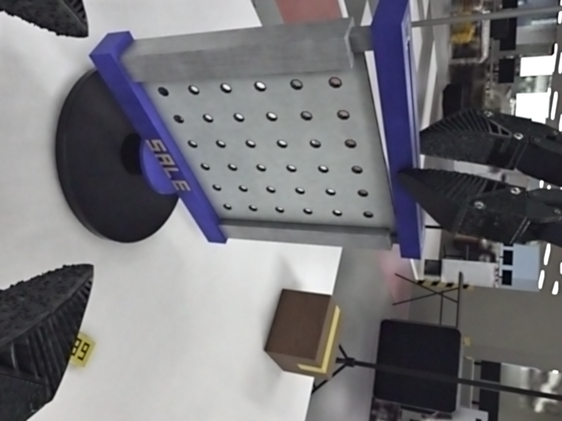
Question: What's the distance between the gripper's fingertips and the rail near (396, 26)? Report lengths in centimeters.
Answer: 15.6 centimeters, roughly.

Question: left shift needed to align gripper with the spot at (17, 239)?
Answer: Yes.

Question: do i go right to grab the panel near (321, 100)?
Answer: Yes.

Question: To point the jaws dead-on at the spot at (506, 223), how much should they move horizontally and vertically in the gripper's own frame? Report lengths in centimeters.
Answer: The sideways and vertical offset from the gripper's axis to the spot at (506, 223) is 19.3 centimeters to the right and 3.9 centimeters down.

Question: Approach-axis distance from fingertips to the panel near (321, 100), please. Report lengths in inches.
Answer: I'd say 5.2 inches.

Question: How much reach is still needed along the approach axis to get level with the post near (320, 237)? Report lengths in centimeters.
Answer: Looks like 22.7 centimeters.

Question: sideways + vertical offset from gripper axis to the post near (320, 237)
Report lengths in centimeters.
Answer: You'd move 8.4 centimeters to the right and 6.7 centimeters down.

